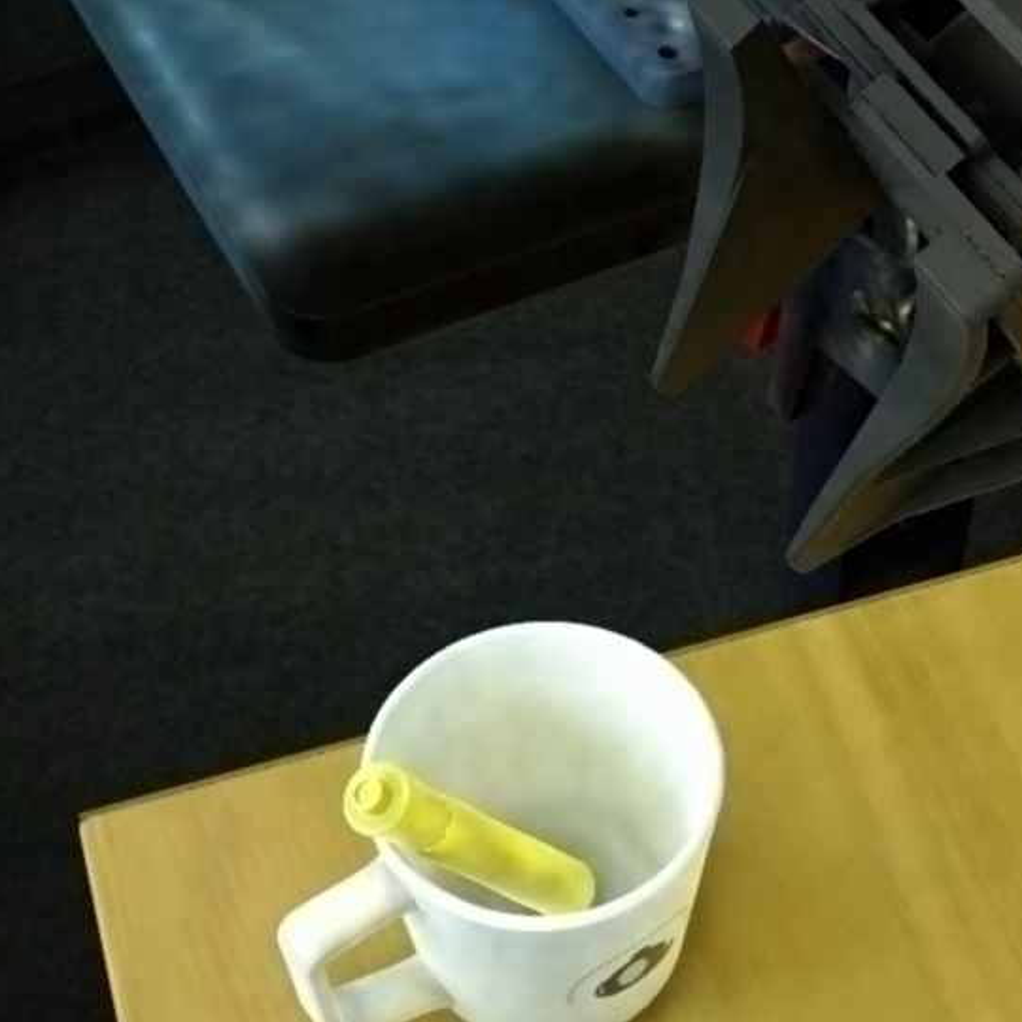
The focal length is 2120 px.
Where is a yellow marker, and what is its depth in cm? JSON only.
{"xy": [484, 837], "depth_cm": 55.6}
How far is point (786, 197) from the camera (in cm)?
53.1
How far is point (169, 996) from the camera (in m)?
0.61
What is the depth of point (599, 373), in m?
1.80
